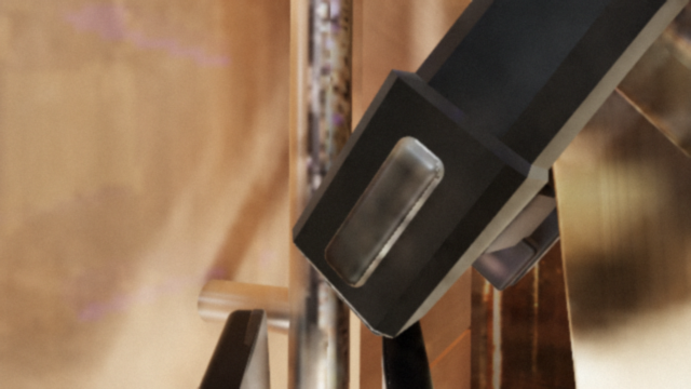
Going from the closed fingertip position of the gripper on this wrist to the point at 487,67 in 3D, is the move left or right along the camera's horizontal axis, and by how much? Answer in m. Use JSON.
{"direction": "right", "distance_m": 0.020}

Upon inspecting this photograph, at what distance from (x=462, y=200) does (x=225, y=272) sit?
0.249 feet

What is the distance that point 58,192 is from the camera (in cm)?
8.1

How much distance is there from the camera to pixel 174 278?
10.3 centimetres

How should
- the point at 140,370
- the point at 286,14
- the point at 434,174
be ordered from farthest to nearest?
the point at 286,14, the point at 140,370, the point at 434,174

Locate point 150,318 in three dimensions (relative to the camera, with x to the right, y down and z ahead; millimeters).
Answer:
(-37, 24, 97)

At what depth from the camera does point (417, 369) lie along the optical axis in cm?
7.5

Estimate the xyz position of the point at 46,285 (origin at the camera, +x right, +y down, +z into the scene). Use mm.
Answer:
(-46, 14, 79)

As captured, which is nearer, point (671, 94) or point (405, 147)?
point (405, 147)

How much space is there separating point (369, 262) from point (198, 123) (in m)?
0.063

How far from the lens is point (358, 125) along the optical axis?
62 mm

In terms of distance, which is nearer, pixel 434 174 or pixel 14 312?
pixel 434 174

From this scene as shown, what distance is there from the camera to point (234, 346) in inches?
3.20

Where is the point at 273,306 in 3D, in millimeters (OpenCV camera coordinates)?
(-14, 21, 98)

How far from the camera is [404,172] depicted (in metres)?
0.056

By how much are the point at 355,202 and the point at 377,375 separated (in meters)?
0.416

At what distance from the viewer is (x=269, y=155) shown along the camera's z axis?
5.15 inches

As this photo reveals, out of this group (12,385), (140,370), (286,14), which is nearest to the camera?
(12,385)

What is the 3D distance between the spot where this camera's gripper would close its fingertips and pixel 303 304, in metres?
0.012

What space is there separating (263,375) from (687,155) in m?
0.078

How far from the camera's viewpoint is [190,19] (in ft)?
0.347

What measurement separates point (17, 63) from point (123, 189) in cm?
2.6

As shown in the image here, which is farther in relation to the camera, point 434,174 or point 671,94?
point 671,94

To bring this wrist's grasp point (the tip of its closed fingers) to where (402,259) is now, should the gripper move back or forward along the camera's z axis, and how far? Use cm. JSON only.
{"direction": "back", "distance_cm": 3.8}

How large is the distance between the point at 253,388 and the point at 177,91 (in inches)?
2.33

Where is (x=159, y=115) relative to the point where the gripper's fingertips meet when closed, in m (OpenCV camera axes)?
(-0.032, -0.046, 0.002)

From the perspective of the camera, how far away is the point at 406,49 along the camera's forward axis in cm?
50.2
